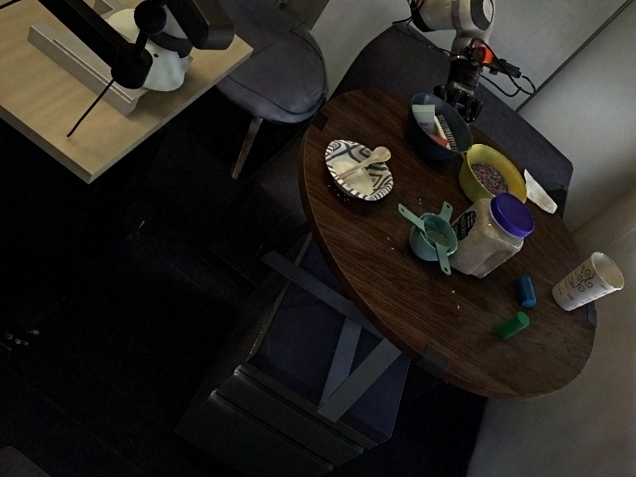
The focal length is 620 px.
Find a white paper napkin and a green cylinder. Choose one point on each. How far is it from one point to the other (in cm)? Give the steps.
White paper napkin: pixel (540, 200), depth ≈ 154.4 cm
Green cylinder: pixel (520, 320), depth ≈ 113.4 cm
Gap across the image ≈ 30.8 cm
Depth gap = 154.4 - 113.4 = 41.0 cm
Straight-line distance = √(gap across the image² + depth gap²) = √(30.8² + 41.0²) = 51.3 cm
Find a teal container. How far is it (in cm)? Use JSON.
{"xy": [449, 234], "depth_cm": 119.9}
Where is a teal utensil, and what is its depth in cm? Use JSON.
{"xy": [440, 246], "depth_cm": 114.1}
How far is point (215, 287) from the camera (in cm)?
224.2
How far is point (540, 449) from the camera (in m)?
1.904
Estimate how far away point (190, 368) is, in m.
2.013
